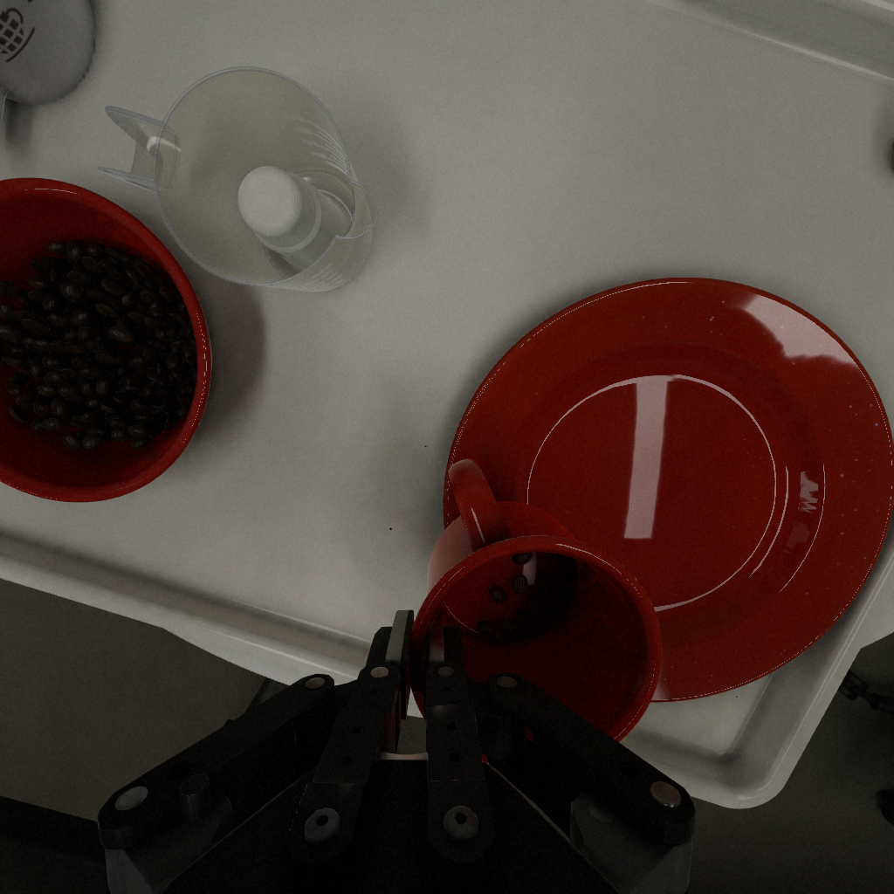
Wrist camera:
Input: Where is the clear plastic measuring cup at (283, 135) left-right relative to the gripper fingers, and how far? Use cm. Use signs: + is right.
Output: -7
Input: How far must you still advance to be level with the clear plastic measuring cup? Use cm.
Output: 8
